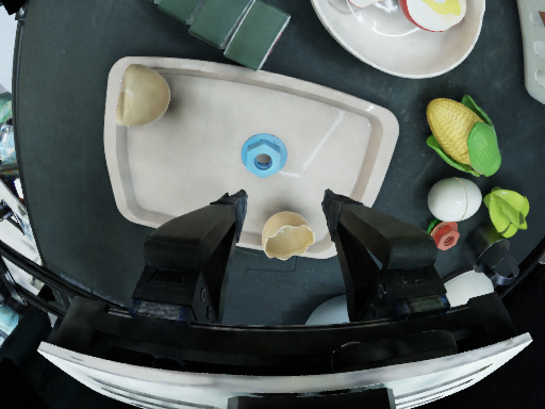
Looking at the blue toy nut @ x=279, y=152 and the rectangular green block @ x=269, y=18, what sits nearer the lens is the rectangular green block.
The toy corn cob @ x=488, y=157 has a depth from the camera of 136 mm.
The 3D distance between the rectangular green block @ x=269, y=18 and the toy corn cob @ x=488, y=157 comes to 171 mm.
